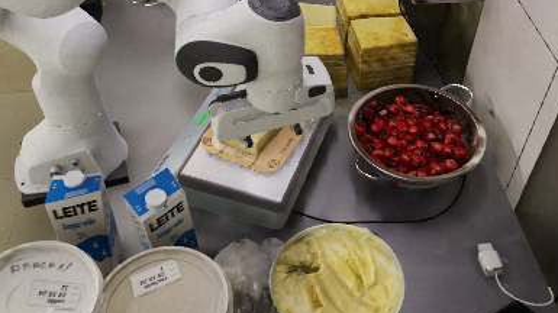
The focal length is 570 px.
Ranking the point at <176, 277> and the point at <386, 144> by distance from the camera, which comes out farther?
point at <386, 144>
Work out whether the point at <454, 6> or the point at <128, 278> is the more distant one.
point at <454, 6>
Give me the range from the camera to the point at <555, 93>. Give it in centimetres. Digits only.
95.2
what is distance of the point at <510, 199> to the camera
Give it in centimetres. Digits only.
116.8
